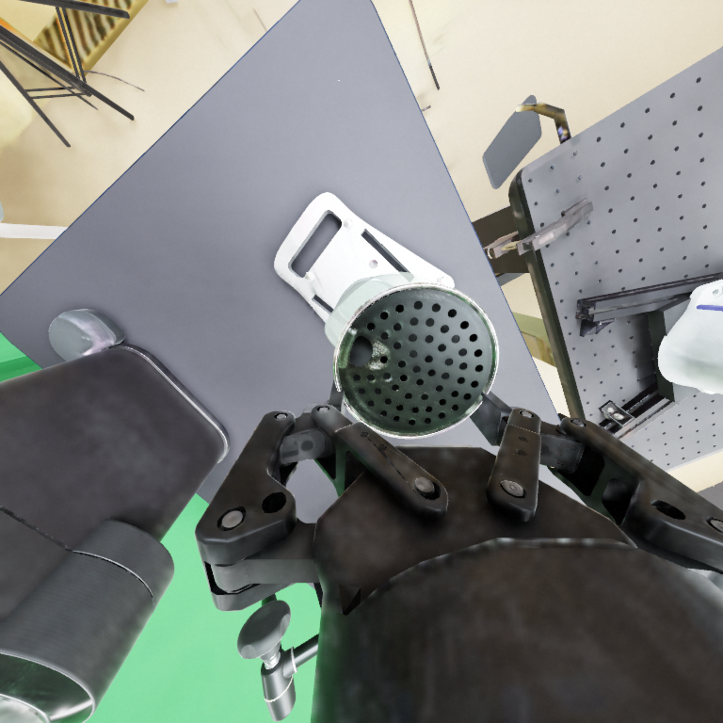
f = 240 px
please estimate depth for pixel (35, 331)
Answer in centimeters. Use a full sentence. Along the camera's viewing axis, pixel (35, 331) is 38.4cm out.
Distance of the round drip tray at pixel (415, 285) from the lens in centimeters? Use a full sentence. The round drip tray at pixel (415, 285) appears at a camera distance of 11.8cm.
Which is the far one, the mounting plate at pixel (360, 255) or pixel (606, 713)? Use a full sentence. Ranking the mounting plate at pixel (360, 255) and pixel (606, 713) by depth, the farther comes out as the mounting plate at pixel (360, 255).
